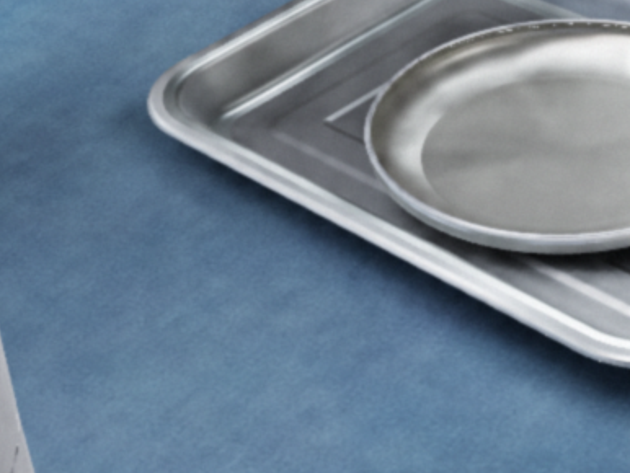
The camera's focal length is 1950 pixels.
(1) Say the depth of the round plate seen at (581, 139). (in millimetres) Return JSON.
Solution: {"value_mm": 679}
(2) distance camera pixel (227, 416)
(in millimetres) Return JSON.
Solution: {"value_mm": 582}
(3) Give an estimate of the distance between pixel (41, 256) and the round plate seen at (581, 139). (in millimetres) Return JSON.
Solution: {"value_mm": 191}
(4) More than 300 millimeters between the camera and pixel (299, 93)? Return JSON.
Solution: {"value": true}
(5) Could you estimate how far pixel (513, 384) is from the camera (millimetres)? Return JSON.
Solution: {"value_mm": 582}
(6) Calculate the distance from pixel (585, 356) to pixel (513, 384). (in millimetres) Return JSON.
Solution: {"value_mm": 25}
